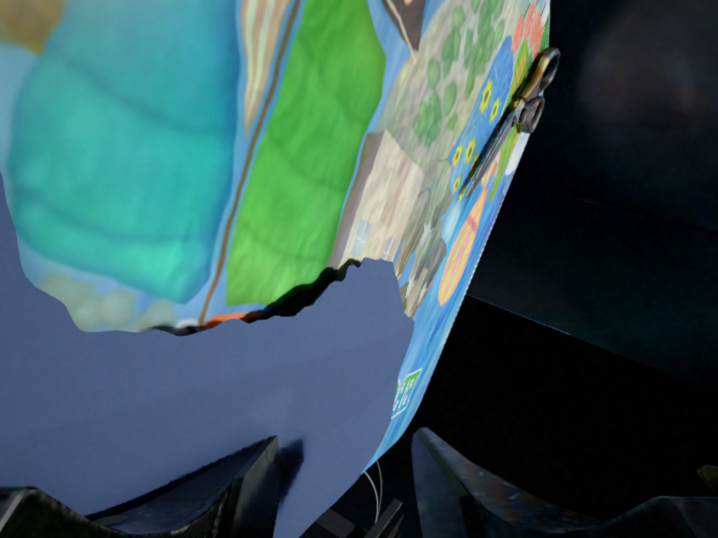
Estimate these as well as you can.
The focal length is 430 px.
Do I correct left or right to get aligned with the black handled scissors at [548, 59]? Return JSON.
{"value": "right"}
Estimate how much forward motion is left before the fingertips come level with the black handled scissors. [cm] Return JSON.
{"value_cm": 29.3}
